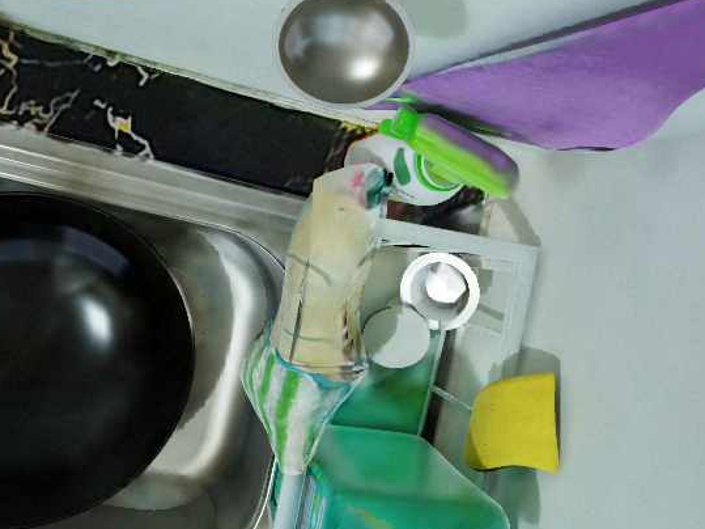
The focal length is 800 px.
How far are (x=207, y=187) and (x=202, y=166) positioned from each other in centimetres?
1.9

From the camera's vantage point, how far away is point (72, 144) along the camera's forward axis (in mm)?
653

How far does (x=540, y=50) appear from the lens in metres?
0.337

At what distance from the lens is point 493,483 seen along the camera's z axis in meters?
0.635

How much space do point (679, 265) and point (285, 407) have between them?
288 mm

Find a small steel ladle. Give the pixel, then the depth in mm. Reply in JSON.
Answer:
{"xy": [314, 45], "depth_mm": 297}

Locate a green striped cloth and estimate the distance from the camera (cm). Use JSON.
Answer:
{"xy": [291, 422], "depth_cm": 57.5}

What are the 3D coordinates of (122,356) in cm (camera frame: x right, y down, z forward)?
(-23.5, 9.4, 83.5)

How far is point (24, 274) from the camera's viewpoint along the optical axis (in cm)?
80.9

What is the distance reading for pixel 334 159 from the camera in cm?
71.0

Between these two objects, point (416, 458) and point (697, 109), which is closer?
point (697, 109)

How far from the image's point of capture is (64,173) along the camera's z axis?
0.657 metres

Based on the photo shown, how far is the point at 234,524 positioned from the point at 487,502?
0.298 metres

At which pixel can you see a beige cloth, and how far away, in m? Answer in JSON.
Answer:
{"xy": [353, 189], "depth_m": 0.587}

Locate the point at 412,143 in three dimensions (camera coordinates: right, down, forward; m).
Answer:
(0.038, -0.076, 0.499)

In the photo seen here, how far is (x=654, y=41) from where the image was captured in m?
0.299

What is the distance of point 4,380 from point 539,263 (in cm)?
53.6

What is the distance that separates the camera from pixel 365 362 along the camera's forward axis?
59.0 cm

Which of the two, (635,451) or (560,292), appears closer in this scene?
(635,451)
